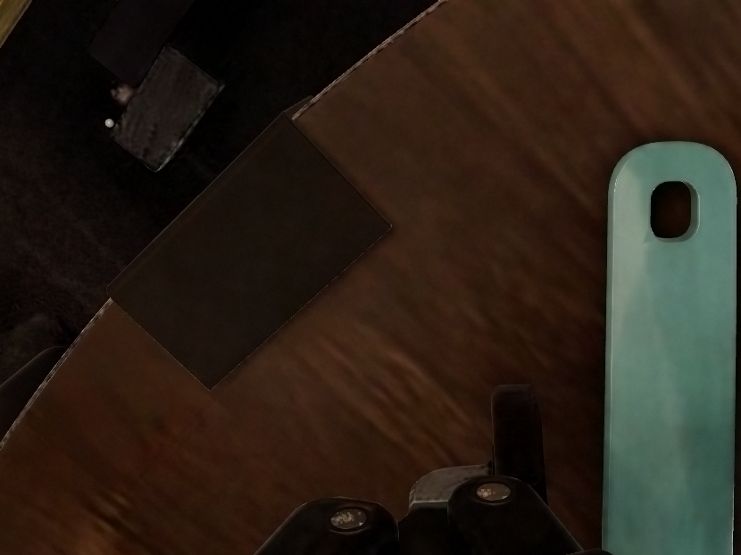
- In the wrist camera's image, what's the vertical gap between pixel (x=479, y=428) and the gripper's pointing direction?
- It's 0.8 cm down.
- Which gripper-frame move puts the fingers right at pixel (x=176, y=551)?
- 9.6 cm left, 3.9 cm down and 1.7 cm forward, relative to the hand.
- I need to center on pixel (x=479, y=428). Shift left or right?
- Going by the photo, left.
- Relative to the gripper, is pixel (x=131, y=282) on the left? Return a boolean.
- true
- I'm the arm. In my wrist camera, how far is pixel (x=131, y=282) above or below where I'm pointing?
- Offset is 2.1 cm up.
